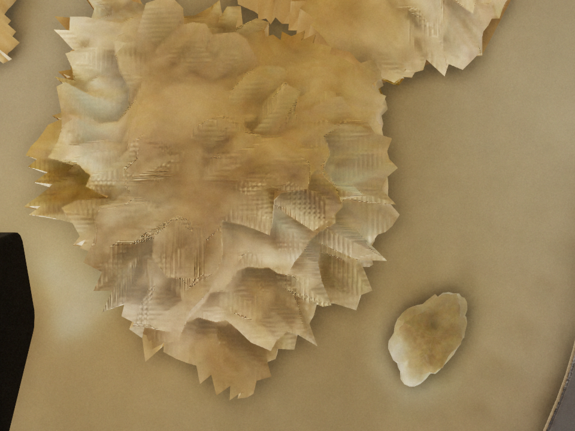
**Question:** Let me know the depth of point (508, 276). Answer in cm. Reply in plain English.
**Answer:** The estimated depth of point (508, 276) from the camera is 16.7 centimetres.

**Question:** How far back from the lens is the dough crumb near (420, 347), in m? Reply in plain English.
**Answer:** From where the picture was taken, the dough crumb near (420, 347) is about 0.160 metres away.

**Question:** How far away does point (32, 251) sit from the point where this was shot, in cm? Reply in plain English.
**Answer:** The depth of point (32, 251) is 16.6 centimetres.

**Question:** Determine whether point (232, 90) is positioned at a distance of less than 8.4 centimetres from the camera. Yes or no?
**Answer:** no

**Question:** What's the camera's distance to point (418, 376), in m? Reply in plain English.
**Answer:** Point (418, 376) sits 0.163 metres from the camera.

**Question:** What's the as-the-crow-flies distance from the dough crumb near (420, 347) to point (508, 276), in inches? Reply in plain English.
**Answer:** Point (508, 276) lies at a distance from the dough crumb near (420, 347) of about 0.9 inches.

